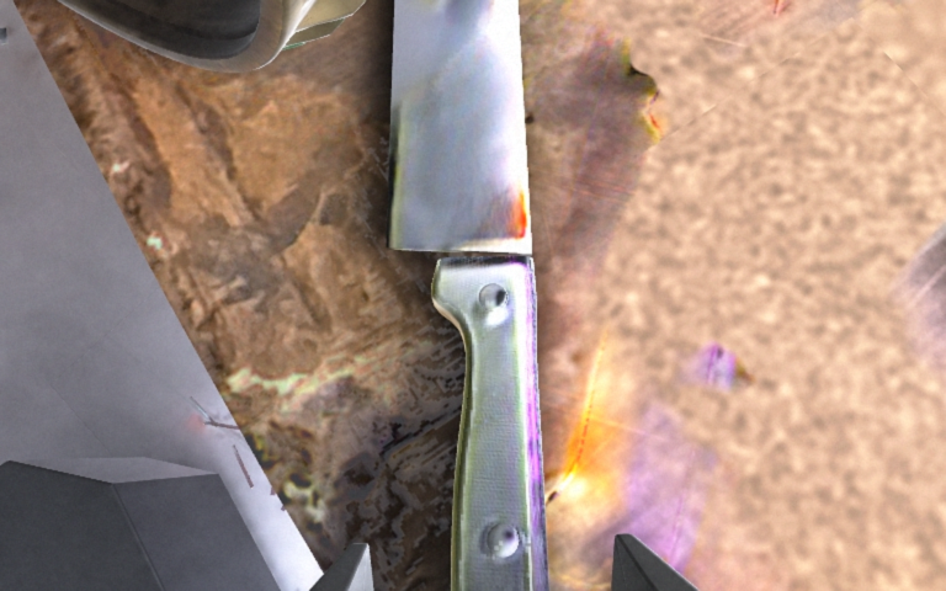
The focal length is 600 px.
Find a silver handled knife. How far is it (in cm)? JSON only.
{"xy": [439, 52], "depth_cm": 14.6}
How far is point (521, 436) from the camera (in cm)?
11.7
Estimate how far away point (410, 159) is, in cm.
13.8
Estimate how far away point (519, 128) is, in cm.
14.0
